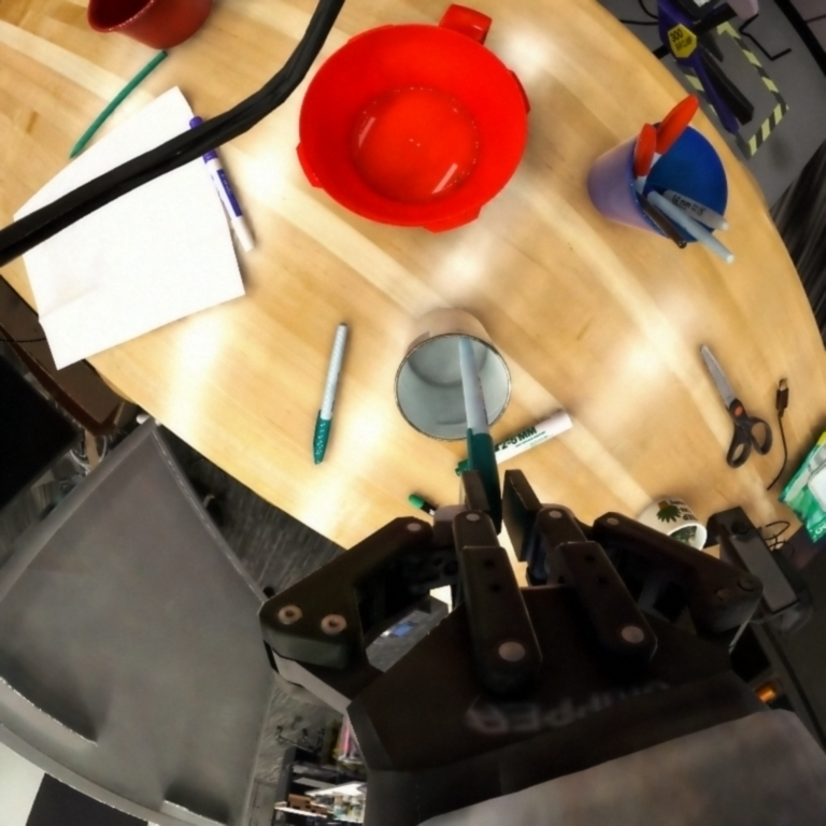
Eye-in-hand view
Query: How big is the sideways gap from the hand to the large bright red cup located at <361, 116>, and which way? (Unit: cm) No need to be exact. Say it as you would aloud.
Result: seven centimetres left
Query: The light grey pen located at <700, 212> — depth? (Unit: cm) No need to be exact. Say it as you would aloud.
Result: eighteen centimetres
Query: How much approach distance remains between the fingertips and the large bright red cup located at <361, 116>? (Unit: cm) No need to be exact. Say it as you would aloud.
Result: fifteen centimetres
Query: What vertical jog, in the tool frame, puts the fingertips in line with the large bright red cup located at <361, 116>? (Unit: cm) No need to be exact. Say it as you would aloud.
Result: twenty-three centimetres up
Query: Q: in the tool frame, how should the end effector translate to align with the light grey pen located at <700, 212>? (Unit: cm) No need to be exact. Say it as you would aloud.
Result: fourteen centimetres right and fourteen centimetres up
